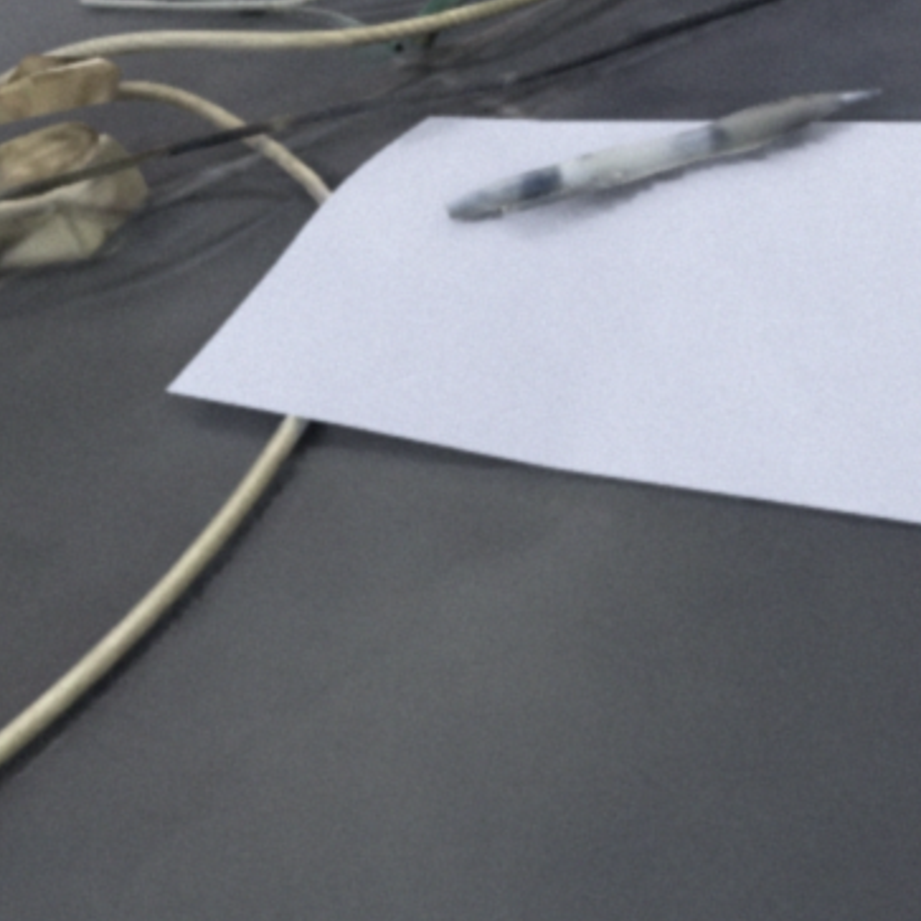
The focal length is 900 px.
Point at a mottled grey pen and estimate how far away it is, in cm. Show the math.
Location: (521, 186)
Edge pixels: (446, 212), (880, 92)
Size in the image = sqrt((880 - 446)**2 + (212 - 92)**2) = 450 px
Physical size ~ 14.6 cm
Depth = focal length * physical size / size in the image = 900 * 14.6 / 450 = 29.2 cm
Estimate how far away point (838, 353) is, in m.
0.230
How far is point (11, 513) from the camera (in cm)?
25.7
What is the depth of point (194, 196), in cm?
35.8
